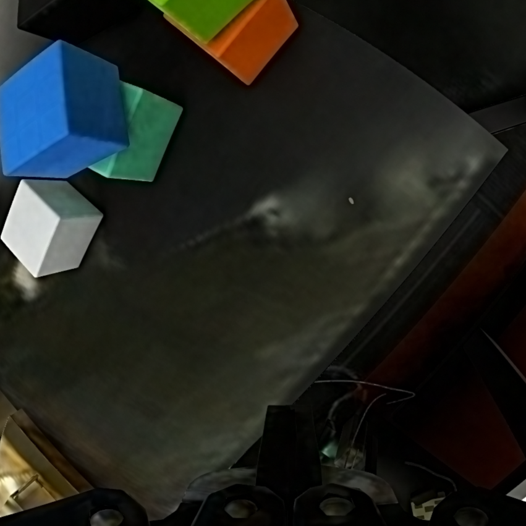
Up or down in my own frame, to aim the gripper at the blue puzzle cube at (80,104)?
Up

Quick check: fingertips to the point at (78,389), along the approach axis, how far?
22.5 centimetres

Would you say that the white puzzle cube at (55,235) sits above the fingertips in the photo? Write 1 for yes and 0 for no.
1

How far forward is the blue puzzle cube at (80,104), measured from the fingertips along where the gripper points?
8.0 centimetres

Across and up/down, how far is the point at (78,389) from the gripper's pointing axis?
20.5 centimetres left, 8.5 centimetres down

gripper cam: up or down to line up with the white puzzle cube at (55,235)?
Up

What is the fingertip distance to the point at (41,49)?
39.9 centimetres

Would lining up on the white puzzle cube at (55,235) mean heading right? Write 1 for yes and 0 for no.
0

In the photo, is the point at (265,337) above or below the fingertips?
Above

